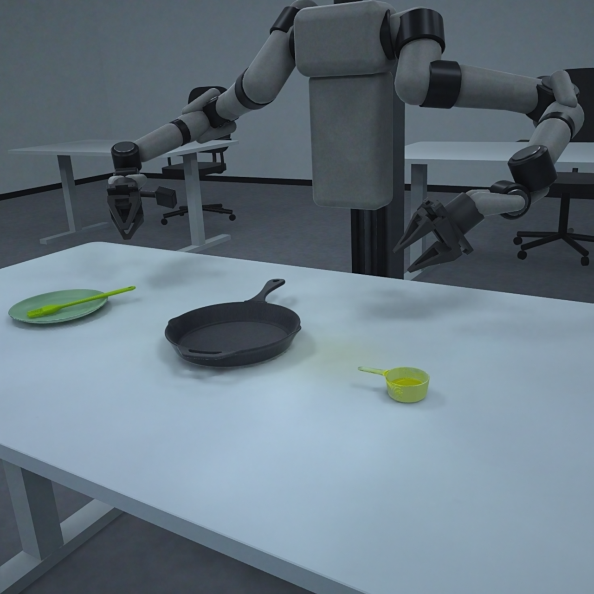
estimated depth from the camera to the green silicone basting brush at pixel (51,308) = 119.9 centimetres
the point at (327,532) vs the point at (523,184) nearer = The point at (327,532)
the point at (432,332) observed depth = 103.8 centimetres
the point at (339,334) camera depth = 105.0 centimetres
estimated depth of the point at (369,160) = 132.8 centimetres
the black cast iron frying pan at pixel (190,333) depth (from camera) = 107.3 centimetres
